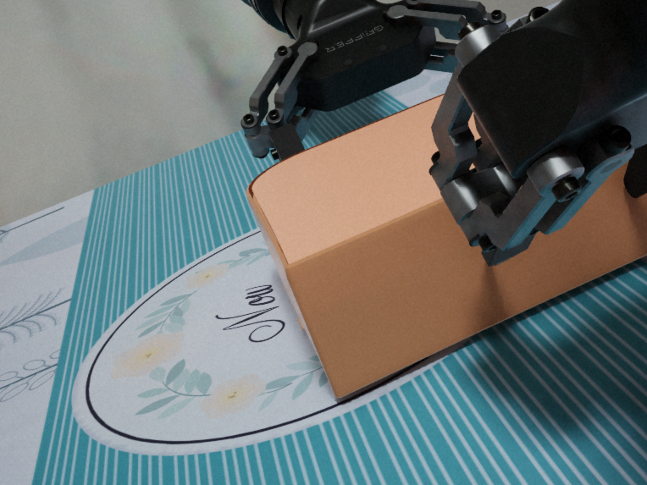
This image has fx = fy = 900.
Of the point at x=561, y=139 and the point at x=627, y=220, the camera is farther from the point at x=627, y=220.
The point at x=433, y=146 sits 0.345 metres from the camera.
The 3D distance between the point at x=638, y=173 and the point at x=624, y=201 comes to 0.019 metres.
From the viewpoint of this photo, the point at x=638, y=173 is 0.286 metres away.
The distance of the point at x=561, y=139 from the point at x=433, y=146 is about 0.173 metres.
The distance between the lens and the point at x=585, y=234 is 0.303 metres.
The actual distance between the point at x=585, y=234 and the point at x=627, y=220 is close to 0.016 metres.
